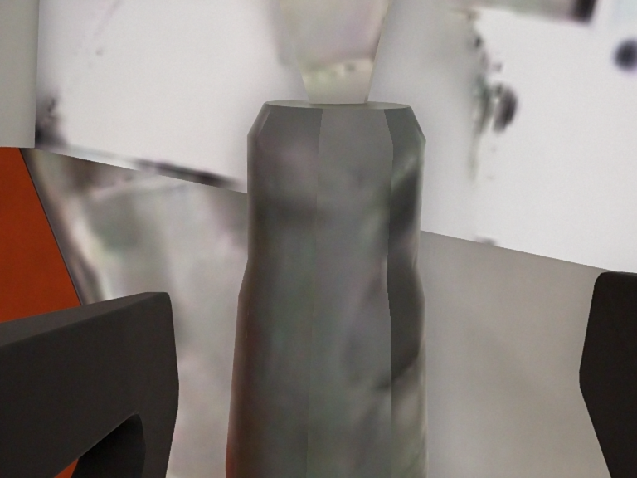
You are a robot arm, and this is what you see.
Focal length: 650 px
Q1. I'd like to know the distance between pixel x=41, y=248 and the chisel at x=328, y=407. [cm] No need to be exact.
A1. 15 centimetres

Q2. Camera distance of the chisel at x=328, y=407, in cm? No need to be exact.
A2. 9 centimetres

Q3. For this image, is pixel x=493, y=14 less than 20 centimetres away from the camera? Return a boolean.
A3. True

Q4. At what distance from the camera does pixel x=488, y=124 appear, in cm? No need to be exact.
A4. 11 centimetres

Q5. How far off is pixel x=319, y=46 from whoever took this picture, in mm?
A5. 94 millimetres

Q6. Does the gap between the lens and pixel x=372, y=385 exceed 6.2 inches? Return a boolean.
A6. False

